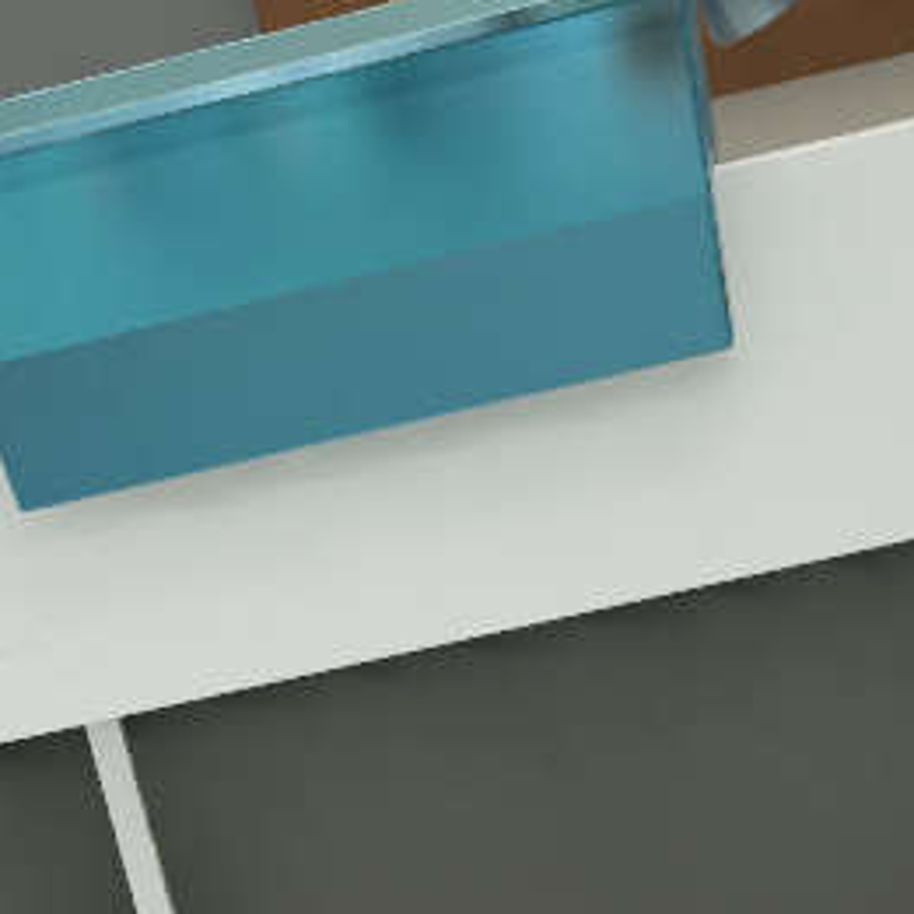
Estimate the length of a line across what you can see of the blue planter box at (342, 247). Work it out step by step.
True size ≈ 11.9 cm
Edges: (290, 65), (394, 427)
Size in the image = √((394 - 290)² + (427 - 65)²) = 377 px
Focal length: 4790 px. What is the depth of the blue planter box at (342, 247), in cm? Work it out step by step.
Depth = focal length × true size / size in the image = 4790 × 11.9 / 377 = 151.2 cm
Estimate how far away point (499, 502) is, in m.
1.538
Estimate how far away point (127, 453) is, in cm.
151.5
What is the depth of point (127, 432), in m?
1.513
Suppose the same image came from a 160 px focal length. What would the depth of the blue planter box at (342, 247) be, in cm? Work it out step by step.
Depth = focal length × true size / size in the image = 160 × 11.9 / 377 = 5.1 cm
